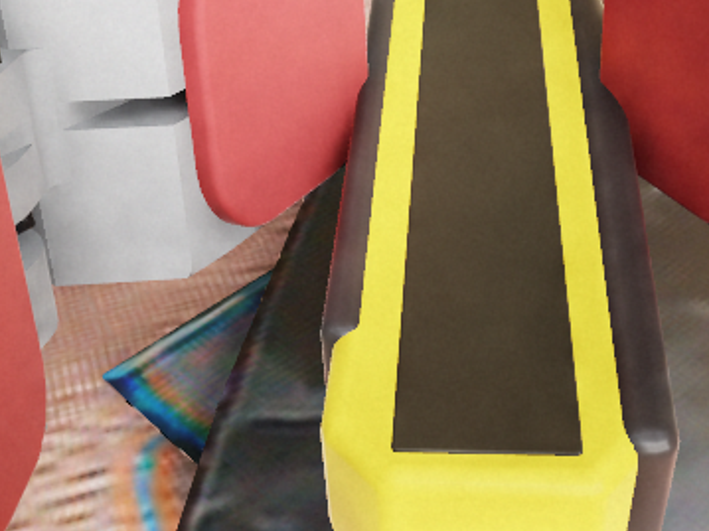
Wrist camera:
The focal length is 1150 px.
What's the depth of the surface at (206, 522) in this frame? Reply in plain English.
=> Measured from the camera, the surface at (206, 522) is 13.5 cm away.
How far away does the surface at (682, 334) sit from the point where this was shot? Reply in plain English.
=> The surface at (682, 334) lies at roughly 15.6 cm from the camera.
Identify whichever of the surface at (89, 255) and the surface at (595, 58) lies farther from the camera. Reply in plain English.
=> For the surface at (89, 255) versus the surface at (595, 58), the deeper object is the surface at (595, 58).
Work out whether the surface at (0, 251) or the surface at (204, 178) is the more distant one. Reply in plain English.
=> Between the surface at (0, 251) and the surface at (204, 178), the one lying at greater depth is the surface at (204, 178).
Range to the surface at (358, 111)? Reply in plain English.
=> Seen from the camera, the surface at (358, 111) lies at a depth of 12.6 cm.
